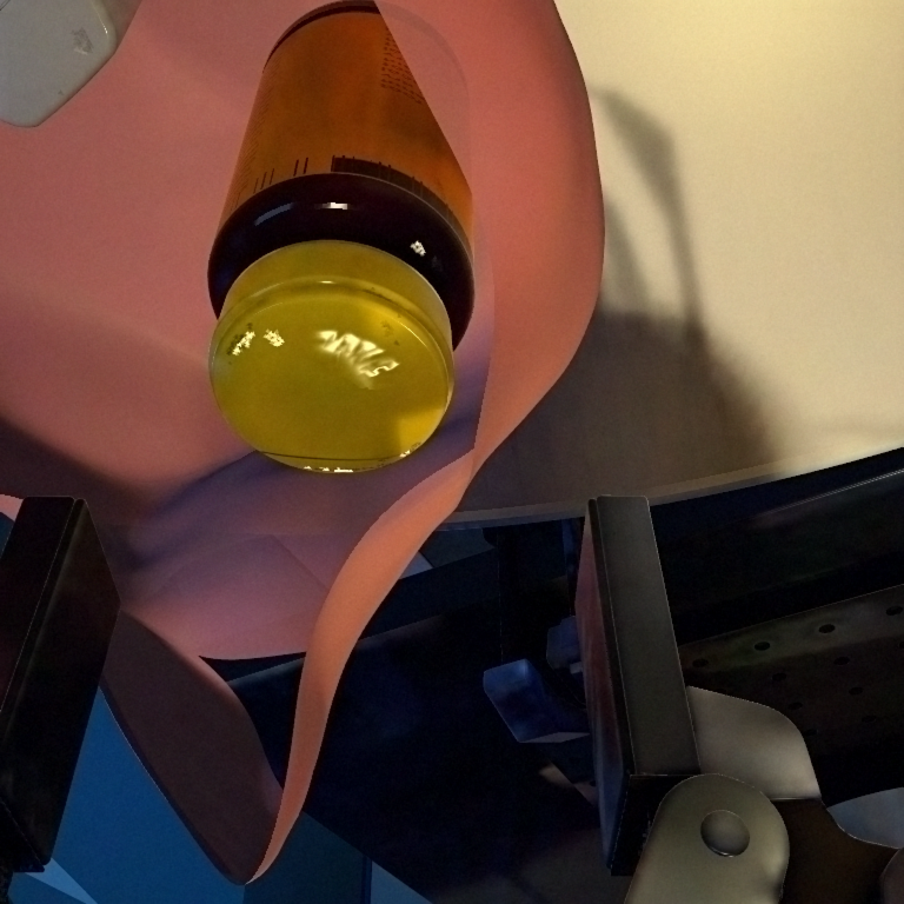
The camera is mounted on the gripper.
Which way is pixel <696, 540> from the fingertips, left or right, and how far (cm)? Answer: Close to 10.4 cm right.
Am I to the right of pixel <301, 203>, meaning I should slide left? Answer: Yes.
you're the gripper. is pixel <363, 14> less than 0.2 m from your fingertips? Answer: Yes.
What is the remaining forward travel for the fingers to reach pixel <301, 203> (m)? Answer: Approx. 0.062 m.
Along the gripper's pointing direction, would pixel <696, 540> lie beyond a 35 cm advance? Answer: No.
